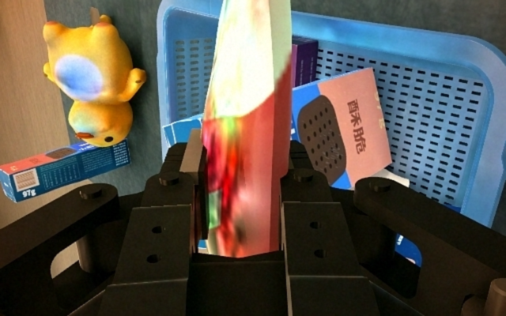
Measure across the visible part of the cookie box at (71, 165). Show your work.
True size: about 20.9 cm
Endpoints: (2, 185), (128, 149)
Apparent size = sqrt((128 - 2)^2 + (185 - 149)^2) = 131 px
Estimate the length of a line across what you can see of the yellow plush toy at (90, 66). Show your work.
True size: about 17.9 cm
Endpoints: (71, 28), (127, 135)
Apparent size = sqrt((127 - 71)^2 + (135 - 28)^2) = 121 px
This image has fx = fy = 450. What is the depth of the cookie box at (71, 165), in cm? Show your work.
Depth = focal length * true size / apparent size = 450 * 20.9 / 131 = 71.8 cm
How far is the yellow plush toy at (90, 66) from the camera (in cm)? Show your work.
Depth = focal length * true size / apparent size = 450 * 17.9 / 121 = 66.6 cm
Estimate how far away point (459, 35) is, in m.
0.27
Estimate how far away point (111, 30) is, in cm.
64.4
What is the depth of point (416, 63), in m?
0.39
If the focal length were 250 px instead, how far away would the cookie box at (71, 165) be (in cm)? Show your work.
Depth = focal length * true size / apparent size = 250 * 20.9 / 131 = 39.9 cm
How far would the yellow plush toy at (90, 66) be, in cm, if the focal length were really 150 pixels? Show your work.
Depth = focal length * true size / apparent size = 150 * 17.9 / 121 = 22.2 cm
